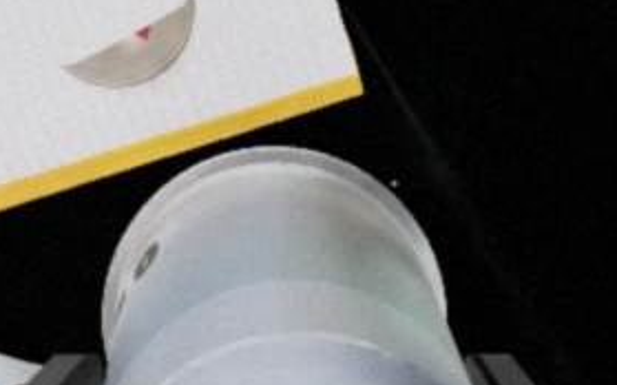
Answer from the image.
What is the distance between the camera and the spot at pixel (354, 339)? around 9.0 cm
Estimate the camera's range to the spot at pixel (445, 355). around 10.2 cm
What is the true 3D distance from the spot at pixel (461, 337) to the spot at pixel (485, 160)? around 9.1 cm
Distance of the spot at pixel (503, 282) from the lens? around 37.1 cm
